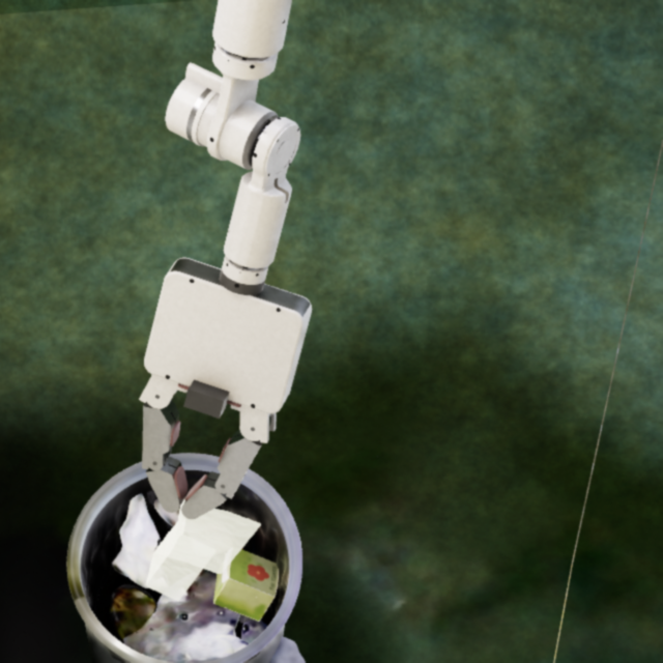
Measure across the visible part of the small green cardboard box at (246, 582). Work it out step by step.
Actual size: about 7.0 cm
Opposite edges: (235, 612), (257, 556)
Size in pixels = sqrt((257 - 235)^2 + (612 - 556)^2) = 60 px
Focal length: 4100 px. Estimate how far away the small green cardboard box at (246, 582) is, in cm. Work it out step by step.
Distance from the camera = focal length * actual size / size in pixels = 4100 * 7.0 / 60 = 478.3 cm
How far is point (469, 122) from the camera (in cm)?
511.9
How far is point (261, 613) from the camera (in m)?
4.646
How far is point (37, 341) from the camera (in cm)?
498.5
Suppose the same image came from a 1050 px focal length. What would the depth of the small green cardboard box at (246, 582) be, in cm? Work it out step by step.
Distance from the camera = focal length * actual size / size in pixels = 1050 * 7.0 / 60 = 122.5 cm
